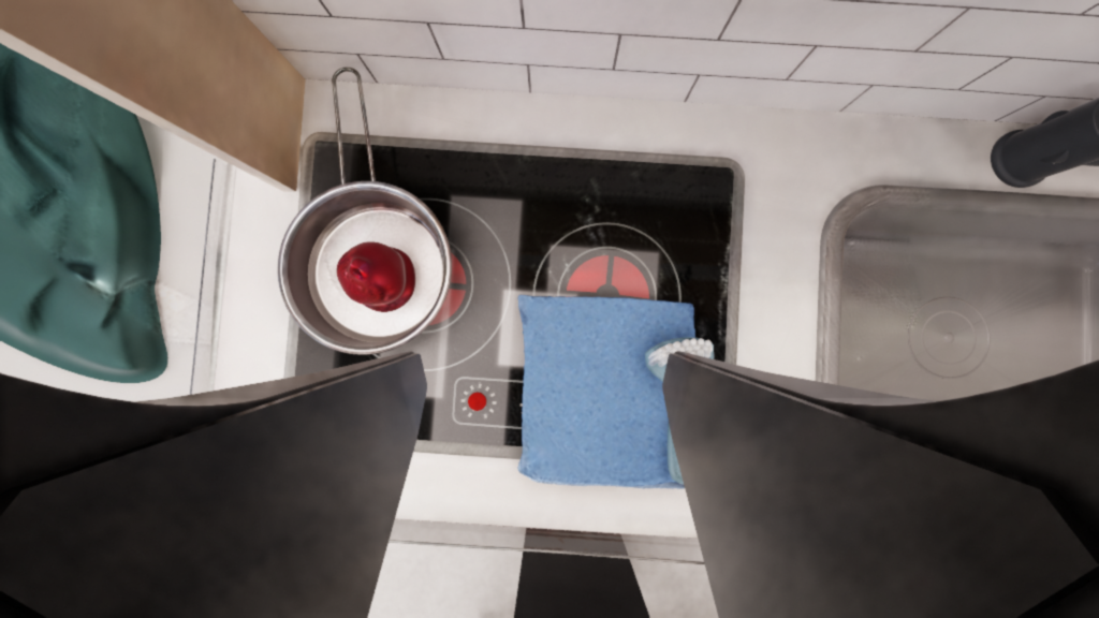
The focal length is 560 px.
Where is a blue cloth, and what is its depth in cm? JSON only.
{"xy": [589, 344], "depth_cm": 34.2}
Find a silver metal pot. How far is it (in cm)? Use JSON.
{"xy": [306, 255], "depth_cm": 34.1}
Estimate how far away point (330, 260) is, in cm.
34.9
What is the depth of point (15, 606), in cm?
3.4
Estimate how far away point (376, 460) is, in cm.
9.3
